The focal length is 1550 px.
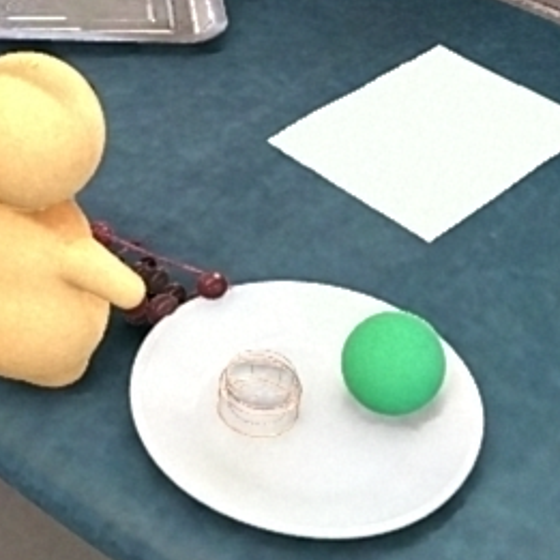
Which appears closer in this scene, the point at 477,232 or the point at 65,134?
the point at 65,134

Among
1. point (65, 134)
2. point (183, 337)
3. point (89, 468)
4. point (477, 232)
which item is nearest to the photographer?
point (65, 134)

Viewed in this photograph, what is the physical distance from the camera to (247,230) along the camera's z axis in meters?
1.051

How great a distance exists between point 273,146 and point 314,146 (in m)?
0.030

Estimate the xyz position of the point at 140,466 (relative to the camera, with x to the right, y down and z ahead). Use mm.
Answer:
(-78, 104, 878)

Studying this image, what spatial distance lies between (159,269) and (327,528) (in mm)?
224

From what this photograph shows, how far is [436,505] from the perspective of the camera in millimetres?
857

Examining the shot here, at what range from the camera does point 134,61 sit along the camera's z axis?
119.5 centimetres

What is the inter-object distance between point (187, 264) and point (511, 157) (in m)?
0.276

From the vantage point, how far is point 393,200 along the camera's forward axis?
109.3cm

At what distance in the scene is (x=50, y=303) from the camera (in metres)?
0.862

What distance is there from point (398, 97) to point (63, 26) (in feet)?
0.884

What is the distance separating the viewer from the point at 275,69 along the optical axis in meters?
1.208

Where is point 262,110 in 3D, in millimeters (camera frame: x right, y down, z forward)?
(-12, -127, 1163)

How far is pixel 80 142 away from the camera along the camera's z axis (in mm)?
817

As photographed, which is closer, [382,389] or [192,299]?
[382,389]

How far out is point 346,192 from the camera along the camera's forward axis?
43.18 inches
